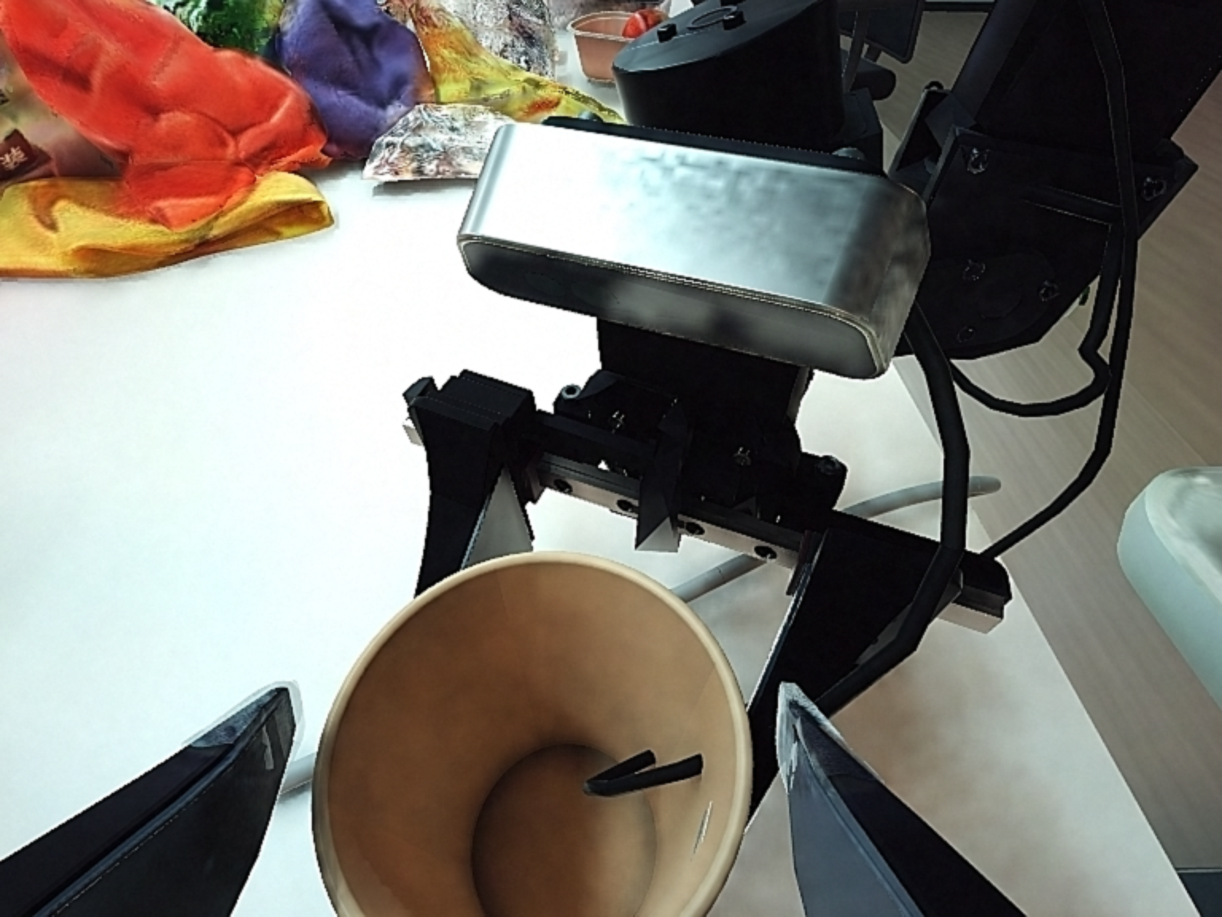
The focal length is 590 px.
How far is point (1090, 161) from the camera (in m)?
0.157
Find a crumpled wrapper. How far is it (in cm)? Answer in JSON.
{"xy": [422, 129], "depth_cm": 47.9}
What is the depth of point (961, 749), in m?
0.203
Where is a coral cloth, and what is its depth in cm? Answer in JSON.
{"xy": [186, 158], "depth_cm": 43.9}
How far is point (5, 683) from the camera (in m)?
0.213
